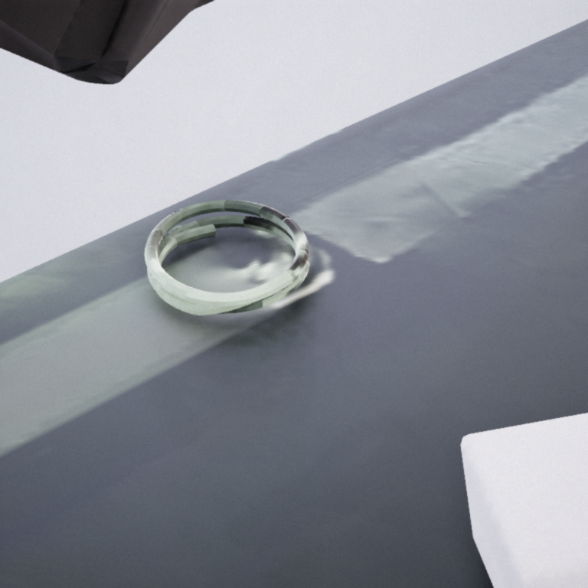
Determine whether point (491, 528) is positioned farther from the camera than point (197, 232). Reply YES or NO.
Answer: NO
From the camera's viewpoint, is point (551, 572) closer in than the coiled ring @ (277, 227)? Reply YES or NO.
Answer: YES
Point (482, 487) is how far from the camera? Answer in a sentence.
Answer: The picture puts point (482, 487) at a depth of 39.0 centimetres.
